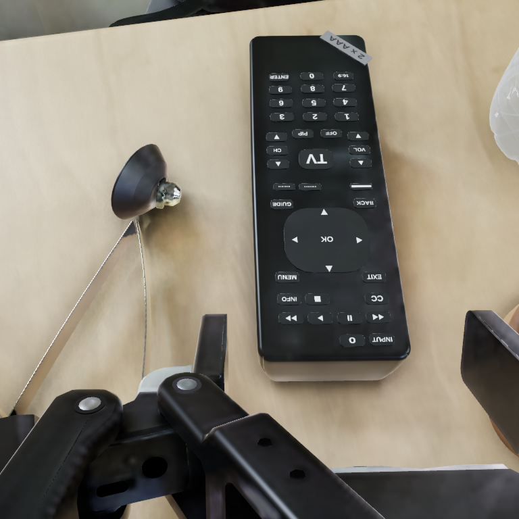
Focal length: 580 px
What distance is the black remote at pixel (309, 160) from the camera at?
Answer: 24.2 centimeters
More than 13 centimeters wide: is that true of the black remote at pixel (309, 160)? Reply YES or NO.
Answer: NO
